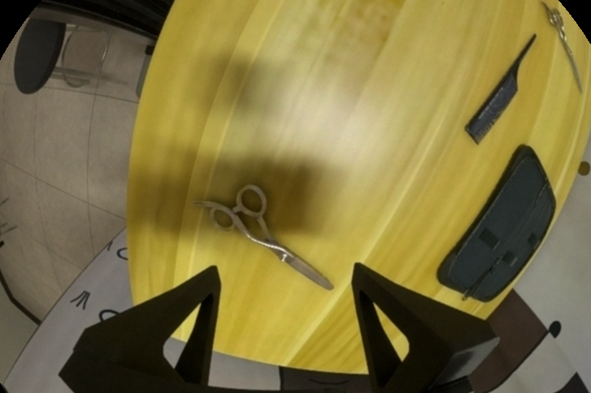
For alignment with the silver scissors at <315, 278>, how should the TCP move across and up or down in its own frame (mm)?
right: 29 mm; down: 86 mm
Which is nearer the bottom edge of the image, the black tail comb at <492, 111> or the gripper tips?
the gripper tips
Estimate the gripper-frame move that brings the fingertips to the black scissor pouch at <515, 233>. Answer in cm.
right: 31.4 cm; down: 4.3 cm; forward: 8.9 cm
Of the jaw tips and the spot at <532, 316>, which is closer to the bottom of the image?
the spot at <532, 316>
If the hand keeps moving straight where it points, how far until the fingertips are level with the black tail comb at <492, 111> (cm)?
9.5 cm
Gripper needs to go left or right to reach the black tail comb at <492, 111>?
right
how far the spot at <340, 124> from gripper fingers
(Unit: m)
0.126 m
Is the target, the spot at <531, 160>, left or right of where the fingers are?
right
